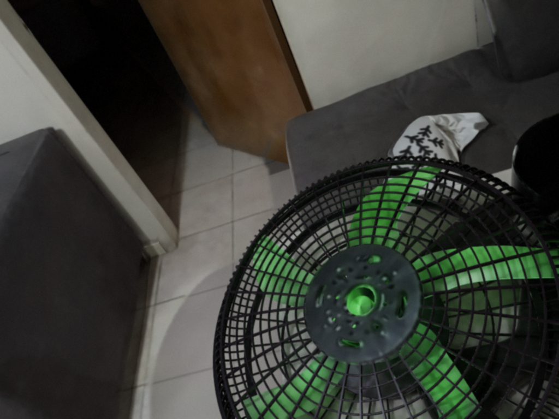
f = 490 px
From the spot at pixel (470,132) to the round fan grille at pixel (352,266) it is 3 feet.
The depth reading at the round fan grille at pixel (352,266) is 2 feet.
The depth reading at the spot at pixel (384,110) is 5 feet.
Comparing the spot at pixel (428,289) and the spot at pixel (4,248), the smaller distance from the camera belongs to the spot at pixel (428,289).
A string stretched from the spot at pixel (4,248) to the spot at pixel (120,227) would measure 2 feet.
